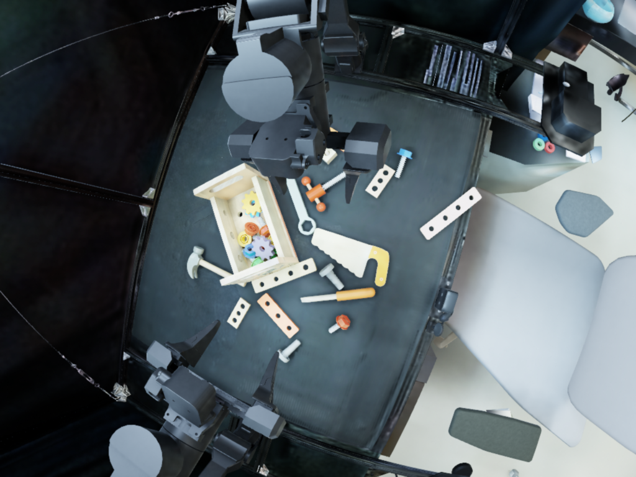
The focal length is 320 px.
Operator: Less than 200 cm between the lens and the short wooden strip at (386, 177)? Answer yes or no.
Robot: Yes.
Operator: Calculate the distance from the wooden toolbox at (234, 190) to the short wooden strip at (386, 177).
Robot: ~32.7 cm.
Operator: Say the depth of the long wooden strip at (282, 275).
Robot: ~68.0 cm.
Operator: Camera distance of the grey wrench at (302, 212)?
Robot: ~67.2 cm.
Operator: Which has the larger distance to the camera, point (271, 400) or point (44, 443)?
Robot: Point (44, 443).
